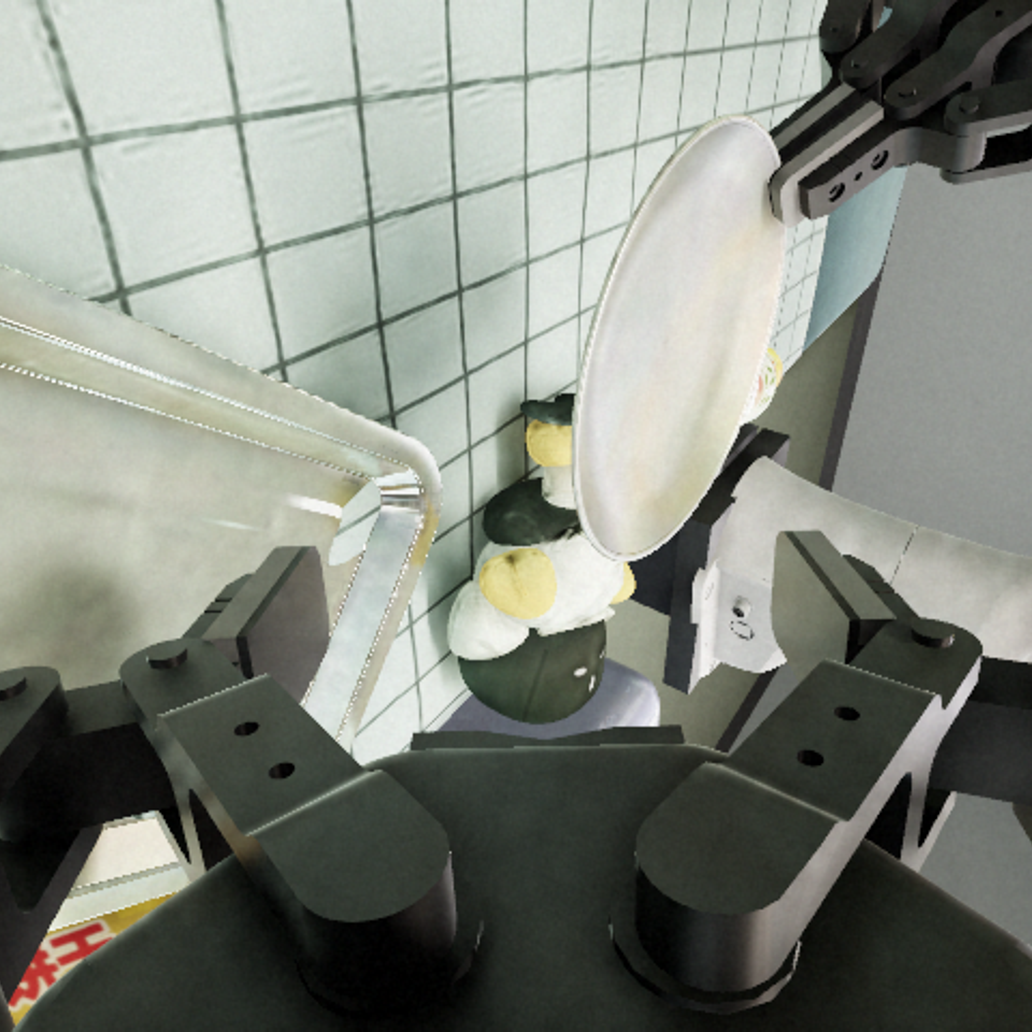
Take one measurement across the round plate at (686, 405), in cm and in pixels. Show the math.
Actual size ~ 13.0 cm
Opposite edges: (605, 556), (752, 116)
Apparent size = sqrt((752 - 605)**2 + (556 - 116)**2) = 464 px
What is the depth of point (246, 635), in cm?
11.3
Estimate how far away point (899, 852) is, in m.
0.087
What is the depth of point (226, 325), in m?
0.241
